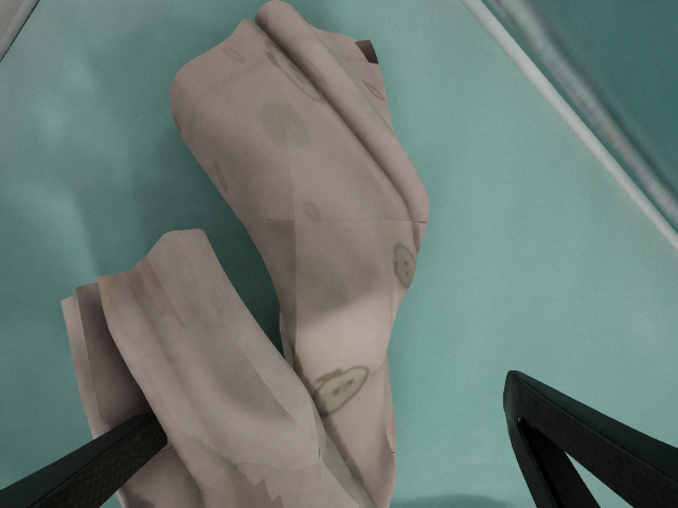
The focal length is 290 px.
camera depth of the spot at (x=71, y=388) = 6 in
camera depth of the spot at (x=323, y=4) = 5 in
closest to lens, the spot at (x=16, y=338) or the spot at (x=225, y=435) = The spot at (x=225, y=435)
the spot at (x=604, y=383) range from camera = 7 in
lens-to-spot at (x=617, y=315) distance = 7 in
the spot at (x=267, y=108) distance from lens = 3 in
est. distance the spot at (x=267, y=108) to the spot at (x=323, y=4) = 3 in
